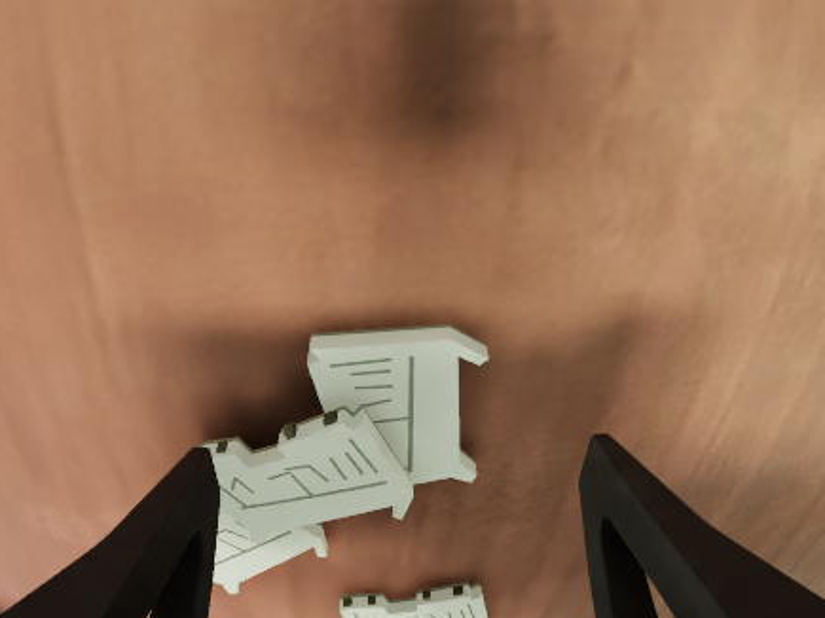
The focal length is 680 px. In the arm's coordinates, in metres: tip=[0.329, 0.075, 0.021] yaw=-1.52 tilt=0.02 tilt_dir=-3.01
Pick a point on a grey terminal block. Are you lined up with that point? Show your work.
Grey terminal block: pixel (414, 402)
Where the gripper would land: (397, 375)
Error right in the image ≈ 0.004 m
Error up in the image ≈ -0.008 m
Image right, in the arm's axes = (cos(yaw), sin(yaw)) = (cos(-1.52), sin(-1.52)) = (0.051, -0.999)
Image up, in the arm's axes = (-sin(yaw), cos(yaw)) = (0.999, 0.051)
Move = error right × image right + error up × image up = 0.004 × (0.051, -0.999) + (-0.008) × (0.999, 0.051) = (-0.008, -0.004) m
Goal = tip + move = (0.329, 0.075) + (-0.008, -0.004) = (0.321, 0.071) m
Distance to move = √((-0.008)² + (-0.004)²) = 0.009 m
Lined up (within 0.02 m)? 0.009 < 0.02, so yes
